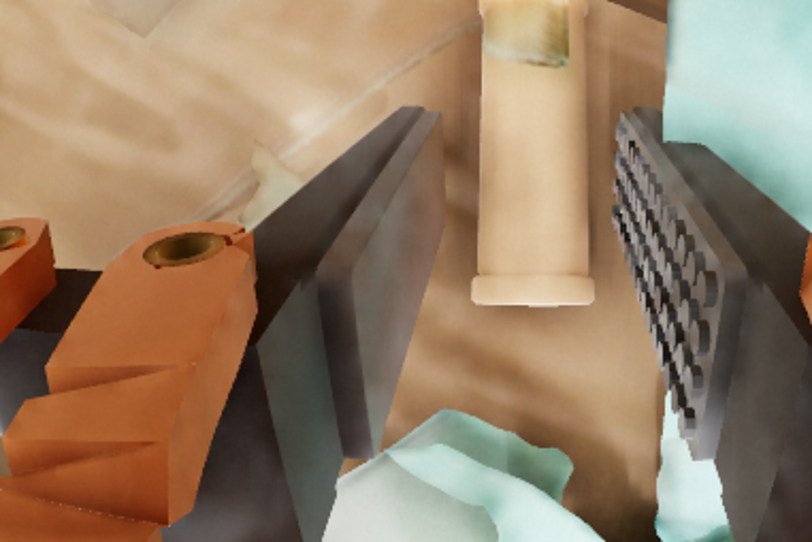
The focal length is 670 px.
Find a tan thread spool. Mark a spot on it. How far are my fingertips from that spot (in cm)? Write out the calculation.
Where the fingertips would meet: pixel (528, 170), depth ≈ 11.3 cm
Tan thread spool: pixel (540, 156), depth ≈ 10.8 cm
Forward = object depth − fingertip depth = 10.8 − 11.3 = -0.5 cm
Right of the fingertips ≈ 0.2 cm
Down from the fingertips ≈ -0.2 cm
Straight-line distance = √(forward² + right² + down²) = √((-0.5)² + 0.2² + (-0.2)²) = 0.6 cm
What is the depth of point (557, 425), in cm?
11.9
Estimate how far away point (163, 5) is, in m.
0.145
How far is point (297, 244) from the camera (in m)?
0.055
